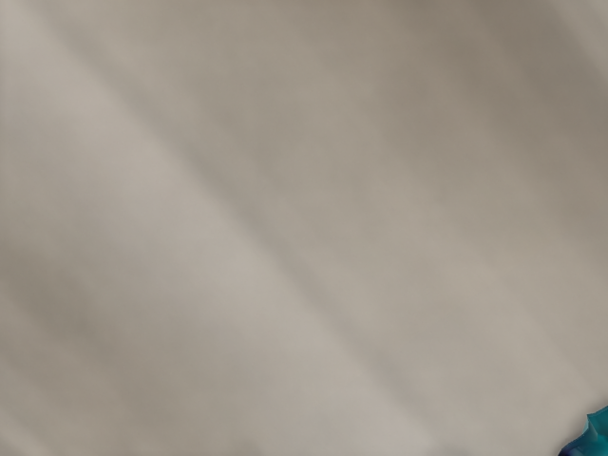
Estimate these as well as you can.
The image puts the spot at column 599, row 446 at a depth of 0.170 metres.
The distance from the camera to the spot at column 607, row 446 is 0.169 metres.
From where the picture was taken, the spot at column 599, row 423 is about 0.171 metres away.
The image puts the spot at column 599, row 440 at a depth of 0.169 metres.
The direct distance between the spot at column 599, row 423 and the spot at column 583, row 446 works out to 0.007 metres.
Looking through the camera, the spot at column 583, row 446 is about 0.172 metres away.
